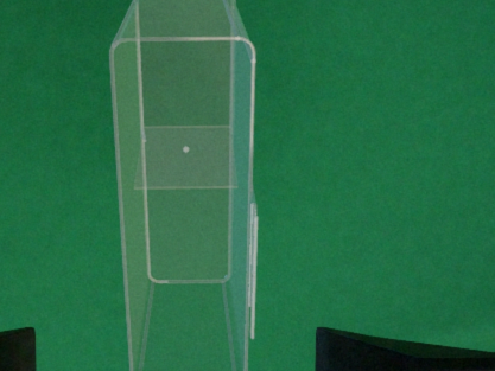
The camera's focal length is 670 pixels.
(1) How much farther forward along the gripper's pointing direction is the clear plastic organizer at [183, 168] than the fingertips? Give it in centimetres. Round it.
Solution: Around 8 centimetres forward.
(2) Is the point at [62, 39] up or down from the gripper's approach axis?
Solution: In the gripper's frame, the vertical direction toward the point at [62, 39] is up.
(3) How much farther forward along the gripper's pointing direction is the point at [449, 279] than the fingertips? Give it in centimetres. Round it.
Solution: Around 14 centimetres forward.
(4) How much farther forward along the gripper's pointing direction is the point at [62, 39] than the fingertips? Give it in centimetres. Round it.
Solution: Around 10 centimetres forward.
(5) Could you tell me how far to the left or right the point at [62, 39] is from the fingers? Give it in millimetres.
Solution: Roughly 49 millimetres to the left for the point at [62, 39].
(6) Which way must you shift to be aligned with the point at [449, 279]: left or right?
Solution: Pretty sure it's right.
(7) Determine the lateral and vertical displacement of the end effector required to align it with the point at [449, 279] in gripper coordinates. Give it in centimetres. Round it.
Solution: The alignment correction needed for the point at [449, 279] in the gripper frame is 13 centimetres to the right and 3 centimetres down.
